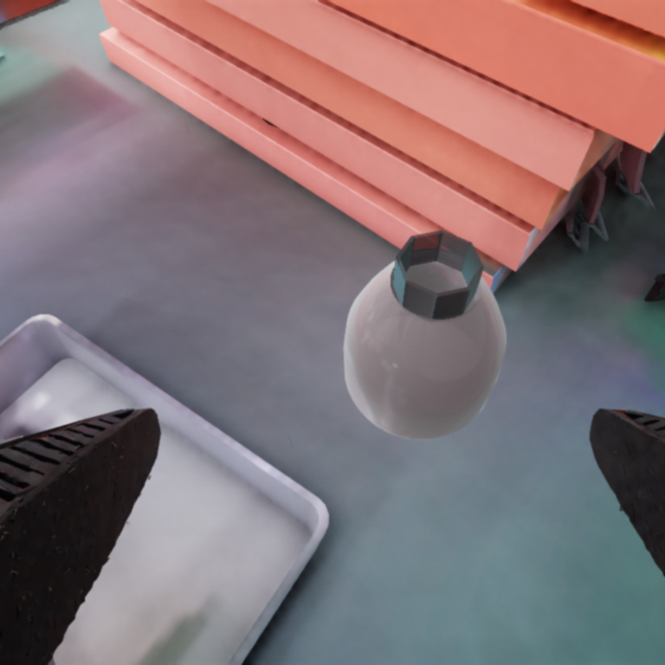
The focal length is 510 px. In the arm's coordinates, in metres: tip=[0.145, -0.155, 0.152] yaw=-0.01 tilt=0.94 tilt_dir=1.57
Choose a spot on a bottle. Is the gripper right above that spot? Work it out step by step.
Bottle: pixel (438, 386)
Where the gripper would land: (367, 490)
Gap right in the image ≈ 0.026 m
Gap up in the image ≈ 0.025 m
Image right, in the arm's axes = (cos(yaw), sin(yaw)) = (cos(-0.01), sin(-0.01)) = (1.000, -0.010)
Image up, in the arm's axes = (-sin(yaw), cos(yaw)) = (0.010, 1.000)
Move = gap right · image right + gap up · image up = 0.026 · (1.000, -0.010) + 0.025 · (0.010, 1.000) = (0.026, 0.025) m
Target = tip + move = (0.145, -0.155) + (0.026, 0.025) = (0.171, -0.130) m
Distance to move = √(0.026² + 0.025²) = 0.036 m
Lined up (within 0.02 m)? 0.036 ≥ 0.02, so no
